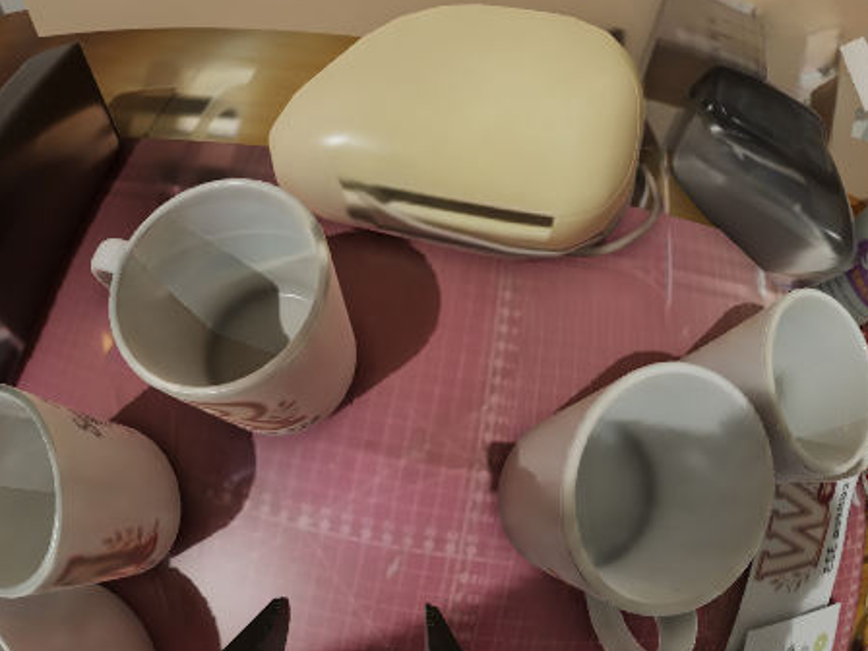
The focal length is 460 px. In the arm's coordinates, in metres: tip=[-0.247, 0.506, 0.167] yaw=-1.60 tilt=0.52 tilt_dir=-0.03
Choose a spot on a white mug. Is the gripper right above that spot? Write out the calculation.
White mug: at (673, 526)
Spot straight below the gripper: (383, 536)
Offset right in the image ≈ 0.130 m
Offset up in the image ≈ -0.004 m
Image right, in the arm's axes = (cos(yaw), sin(yaw)) = (cos(-1.60), sin(-1.60)) = (-0.029, -1.000)
Image up, in the arm's axes = (-sin(yaw), cos(yaw)) = (1.000, -0.029)
Move = offset right × image right + offset up × image up = 0.130 × (-0.029, -1.000) + (-0.004) × (1.000, -0.029) = (-0.008, -0.130) m
Target = tip + move = (-0.247, 0.506) + (-0.008, -0.130) = (-0.255, 0.376) m
Length of the move = √((-0.008)² + (-0.130)²) = 0.130 m
Lined up (within 0.02 m)? 0.130 ≥ 0.02, so no
